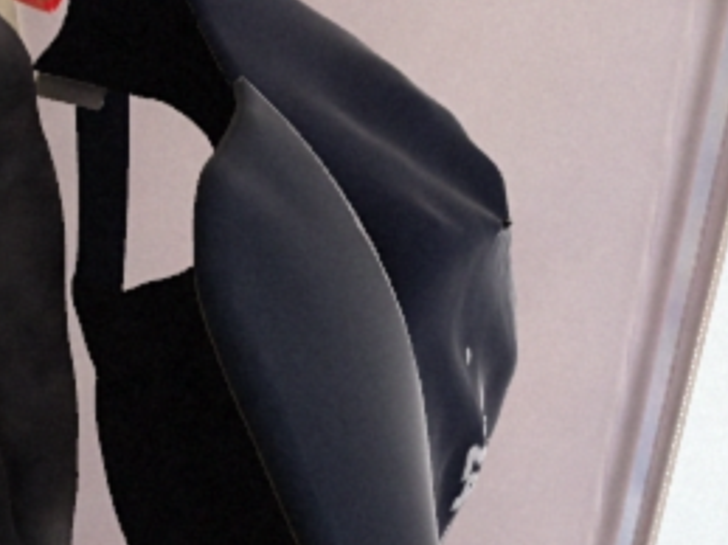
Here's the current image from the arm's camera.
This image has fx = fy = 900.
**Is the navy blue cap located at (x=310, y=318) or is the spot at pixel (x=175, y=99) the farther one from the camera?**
The spot at pixel (x=175, y=99).

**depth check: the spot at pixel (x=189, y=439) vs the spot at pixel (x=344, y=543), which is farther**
The spot at pixel (x=189, y=439).

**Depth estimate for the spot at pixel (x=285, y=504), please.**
8.5 cm.

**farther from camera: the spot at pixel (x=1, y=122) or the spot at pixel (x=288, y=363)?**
The spot at pixel (x=1, y=122).

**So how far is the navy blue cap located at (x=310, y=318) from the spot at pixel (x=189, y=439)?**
23.4 cm.

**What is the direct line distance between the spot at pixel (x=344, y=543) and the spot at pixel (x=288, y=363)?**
2.1 cm.

